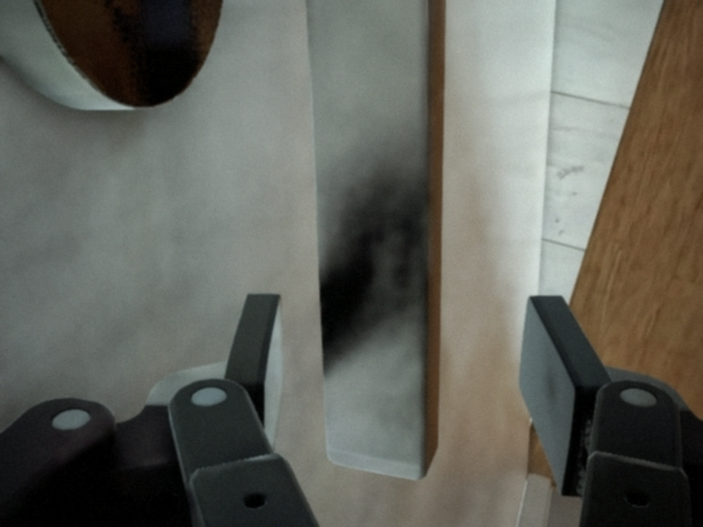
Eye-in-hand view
Is point x=154, y=526 less than 220 mm out from the lens?
Options: No | Yes
Yes
What is the true 3D distance from point x=154, y=526 to point x=577, y=270?
Options: 238 mm | 113 mm | 499 mm | 1046 mm
1046 mm
How far is point x=577, y=270 from where the picture was taken?
Options: 559 mm | 144 mm | 283 mm | 1103 mm
1103 mm
